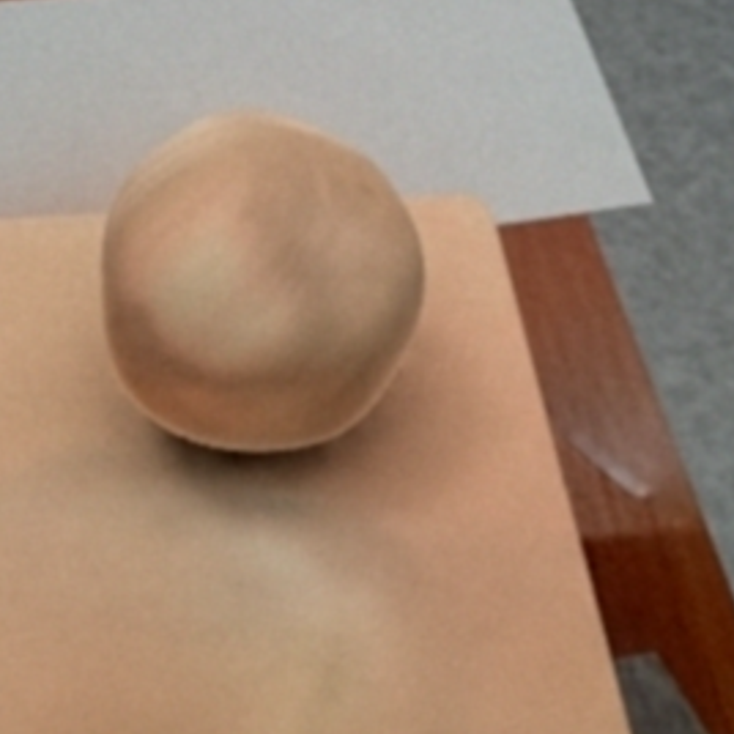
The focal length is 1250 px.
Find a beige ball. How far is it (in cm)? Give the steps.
Location: (283, 275)
Opposite edges: (261, 109), (261, 448)
Size in the image = 448 - 109 = 339 px
Actual size ≈ 4.8 cm
Depth = focal length · actual size / size in the image = 1250 · 4.8 / 339 = 17.7 cm
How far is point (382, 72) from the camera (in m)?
0.445
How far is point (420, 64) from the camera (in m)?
0.450
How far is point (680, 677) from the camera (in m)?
0.281
